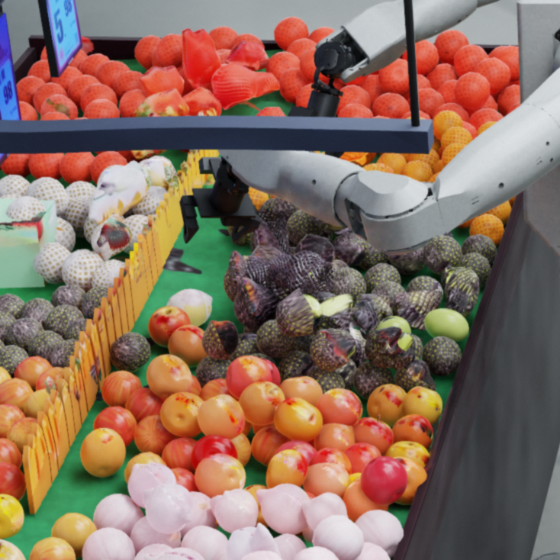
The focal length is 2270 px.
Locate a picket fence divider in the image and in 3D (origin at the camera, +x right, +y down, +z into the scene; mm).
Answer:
[85, 374], at (-347, 169, 4056)

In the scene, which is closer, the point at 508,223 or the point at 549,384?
the point at 508,223

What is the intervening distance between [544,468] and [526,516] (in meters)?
0.284

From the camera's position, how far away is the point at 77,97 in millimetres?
5320

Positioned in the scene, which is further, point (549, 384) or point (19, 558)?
point (549, 384)

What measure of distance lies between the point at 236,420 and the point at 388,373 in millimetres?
388

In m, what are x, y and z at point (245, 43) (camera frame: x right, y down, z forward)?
(-0.081, -0.549, 5.287)

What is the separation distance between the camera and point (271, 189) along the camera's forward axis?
375.7 cm

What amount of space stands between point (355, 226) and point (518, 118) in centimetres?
31.1

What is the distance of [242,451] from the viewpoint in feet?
12.769

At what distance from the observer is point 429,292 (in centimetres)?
431.4

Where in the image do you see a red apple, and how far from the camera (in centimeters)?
[378,487], 370.8 centimeters

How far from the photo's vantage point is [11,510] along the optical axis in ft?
12.259

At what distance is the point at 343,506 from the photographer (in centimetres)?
362.4

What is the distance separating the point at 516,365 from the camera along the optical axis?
4.827m

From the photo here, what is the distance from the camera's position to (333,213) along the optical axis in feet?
11.925

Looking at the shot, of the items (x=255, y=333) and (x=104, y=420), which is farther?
(x=255, y=333)

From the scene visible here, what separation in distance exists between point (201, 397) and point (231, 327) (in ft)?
0.467

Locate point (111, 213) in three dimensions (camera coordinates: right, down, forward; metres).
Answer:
(-0.340, -0.134, 4.578)
